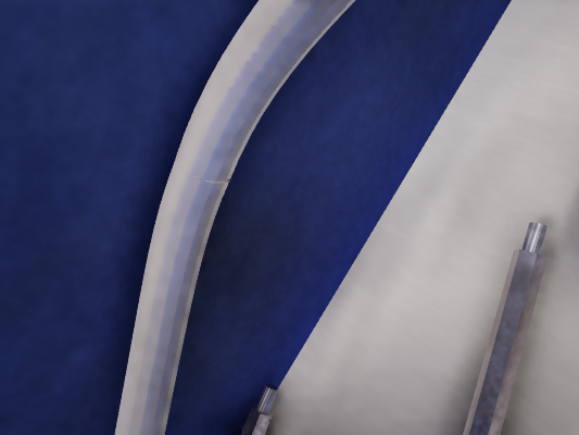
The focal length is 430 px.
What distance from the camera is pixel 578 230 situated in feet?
0.246

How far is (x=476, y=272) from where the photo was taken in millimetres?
83

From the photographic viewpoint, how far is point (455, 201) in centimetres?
8.9

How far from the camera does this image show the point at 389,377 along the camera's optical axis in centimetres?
8.7

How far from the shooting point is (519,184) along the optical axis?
8.2 cm

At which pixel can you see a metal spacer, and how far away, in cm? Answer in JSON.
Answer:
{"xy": [499, 390], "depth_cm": 7.1}

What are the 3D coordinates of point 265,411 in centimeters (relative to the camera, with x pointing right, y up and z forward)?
(-0.5, -4.4, 9.8)

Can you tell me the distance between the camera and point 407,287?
9.0cm

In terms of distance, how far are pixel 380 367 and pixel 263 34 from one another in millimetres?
71

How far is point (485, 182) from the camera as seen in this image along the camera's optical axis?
0.086 metres

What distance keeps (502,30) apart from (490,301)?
0.192 feet

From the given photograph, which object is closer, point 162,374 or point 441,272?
point 162,374

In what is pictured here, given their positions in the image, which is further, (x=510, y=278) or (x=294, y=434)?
(x=294, y=434)

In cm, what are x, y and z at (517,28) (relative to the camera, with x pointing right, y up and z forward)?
(4.9, 4.0, 9.1)

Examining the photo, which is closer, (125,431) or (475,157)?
(125,431)

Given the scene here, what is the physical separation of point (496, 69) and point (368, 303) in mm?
58

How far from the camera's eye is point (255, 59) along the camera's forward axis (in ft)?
0.145

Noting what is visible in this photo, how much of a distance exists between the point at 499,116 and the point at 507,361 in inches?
1.91
